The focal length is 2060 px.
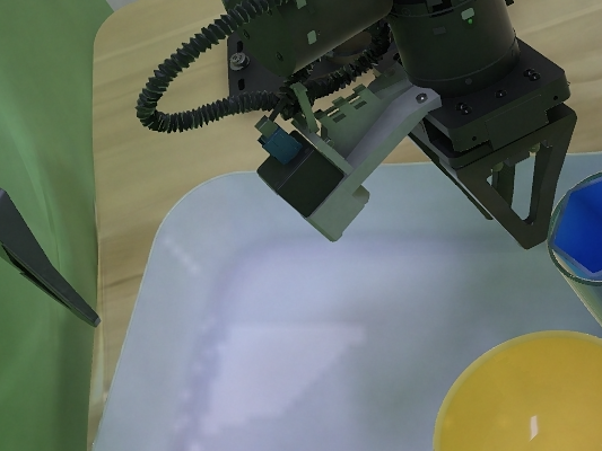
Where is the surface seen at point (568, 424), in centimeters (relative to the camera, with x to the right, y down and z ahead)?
(14.6, 10.9, 112.6)

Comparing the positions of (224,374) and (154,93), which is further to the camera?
(224,374)

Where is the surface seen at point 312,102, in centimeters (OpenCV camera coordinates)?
(0.6, -6.1, 100.7)

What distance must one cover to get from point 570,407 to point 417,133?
0.198m

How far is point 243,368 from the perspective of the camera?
50.78 inches

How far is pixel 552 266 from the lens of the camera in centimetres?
123.0

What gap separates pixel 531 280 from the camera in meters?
1.231

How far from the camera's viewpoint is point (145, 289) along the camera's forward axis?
126.3cm

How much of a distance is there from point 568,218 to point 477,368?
0.313ft

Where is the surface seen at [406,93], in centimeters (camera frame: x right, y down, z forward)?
(5.2, -6.5, 101.1)

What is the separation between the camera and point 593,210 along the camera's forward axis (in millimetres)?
1135

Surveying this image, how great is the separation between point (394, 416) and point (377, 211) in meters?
0.132

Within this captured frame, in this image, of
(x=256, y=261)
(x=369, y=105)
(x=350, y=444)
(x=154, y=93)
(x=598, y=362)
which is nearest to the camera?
(x=154, y=93)

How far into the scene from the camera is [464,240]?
49.80 inches

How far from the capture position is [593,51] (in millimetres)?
1311

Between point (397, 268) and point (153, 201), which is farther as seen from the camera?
point (153, 201)

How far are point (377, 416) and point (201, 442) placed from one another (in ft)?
0.389

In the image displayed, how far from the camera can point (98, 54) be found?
4.962ft

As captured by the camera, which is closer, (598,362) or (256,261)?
(598,362)

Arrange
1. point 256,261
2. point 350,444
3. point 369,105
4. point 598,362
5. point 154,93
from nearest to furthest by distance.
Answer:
1. point 154,93
2. point 369,105
3. point 598,362
4. point 350,444
5. point 256,261

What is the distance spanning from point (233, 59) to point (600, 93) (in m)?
0.269

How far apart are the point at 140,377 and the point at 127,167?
22.9cm

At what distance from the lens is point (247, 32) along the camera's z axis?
0.963m
